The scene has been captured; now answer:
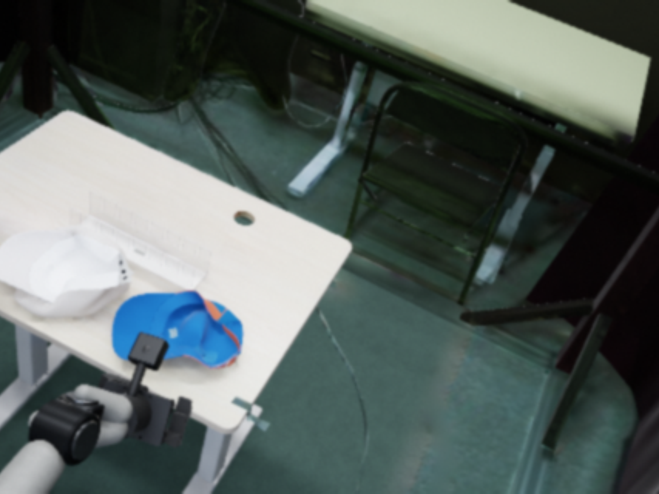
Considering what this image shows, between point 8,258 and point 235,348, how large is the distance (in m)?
0.469

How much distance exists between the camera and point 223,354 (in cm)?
143.9

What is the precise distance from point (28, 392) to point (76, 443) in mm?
1320

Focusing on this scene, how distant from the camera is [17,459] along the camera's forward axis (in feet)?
2.734

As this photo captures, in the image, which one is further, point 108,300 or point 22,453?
point 108,300

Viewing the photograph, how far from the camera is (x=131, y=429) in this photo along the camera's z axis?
0.987 m

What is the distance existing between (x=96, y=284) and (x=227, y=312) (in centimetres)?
26.0

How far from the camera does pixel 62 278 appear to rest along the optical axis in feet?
4.855

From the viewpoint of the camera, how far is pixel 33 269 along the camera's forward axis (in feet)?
4.773

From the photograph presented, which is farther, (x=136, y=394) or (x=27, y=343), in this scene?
(x=27, y=343)

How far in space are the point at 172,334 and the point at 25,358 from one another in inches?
29.81

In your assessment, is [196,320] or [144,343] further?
[196,320]

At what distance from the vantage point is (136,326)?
1422 mm

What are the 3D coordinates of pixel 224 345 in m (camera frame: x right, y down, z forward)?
(-0.202, 0.188, 1.456)

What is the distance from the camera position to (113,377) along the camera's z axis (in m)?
1.067

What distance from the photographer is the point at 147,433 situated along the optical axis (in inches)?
40.56

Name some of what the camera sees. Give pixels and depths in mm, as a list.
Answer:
- clear slotted rack [185, 267]: 1496 mm
- white cap [62, 270]: 1494 mm

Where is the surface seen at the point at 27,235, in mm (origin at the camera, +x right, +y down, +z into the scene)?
(-595, -23, 1482)
